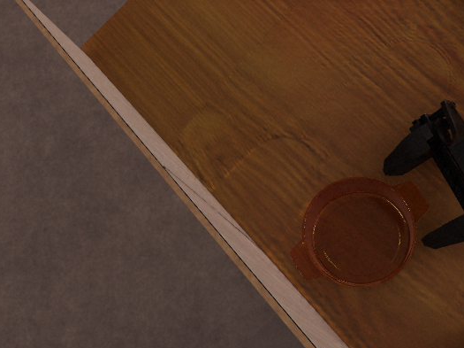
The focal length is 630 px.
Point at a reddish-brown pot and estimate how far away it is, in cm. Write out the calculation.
Pixel: (358, 240)
Endpoints: (302, 222), (416, 239)
Apparent size = √((416 - 302)² + (239 - 222)²) = 115 px
Actual size ≈ 8.5 cm
Depth = focal length × actual size / apparent size = 630 × 8.5 / 115 = 46.6 cm
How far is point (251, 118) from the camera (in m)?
0.566
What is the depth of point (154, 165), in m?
0.405
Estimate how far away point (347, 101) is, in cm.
54.4
